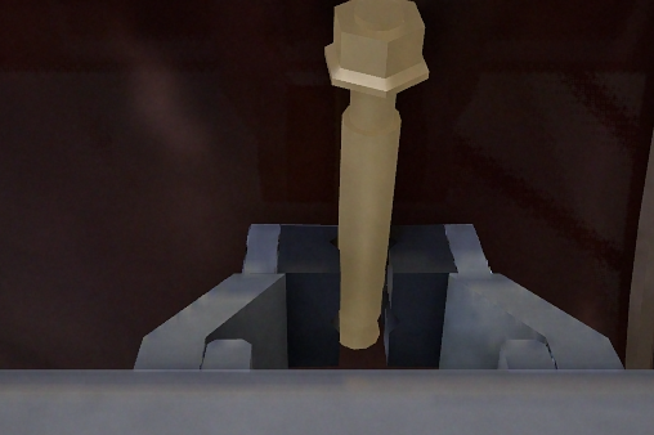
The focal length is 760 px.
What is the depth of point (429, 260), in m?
0.113
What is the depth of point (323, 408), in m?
0.072
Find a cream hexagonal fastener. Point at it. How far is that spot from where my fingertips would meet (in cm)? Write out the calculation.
Where the fingertips would meet: pixel (358, 255), depth: about 13.1 cm
Cream hexagonal fastener: pixel (357, 48), depth: about 8.9 cm
Forward = object depth - fingertip depth = 8.9 - 13.1 = -4.2 cm
Right of the fingertips: about -0.3 cm
Down from the fingertips: about -2.6 cm
Total distance = sqrt(forward^2 + right^2 + down^2) = sqrt((-4.2)^2 + (-0.3)^2 + (-2.6)^2) = 4.9 cm
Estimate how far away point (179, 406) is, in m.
0.072
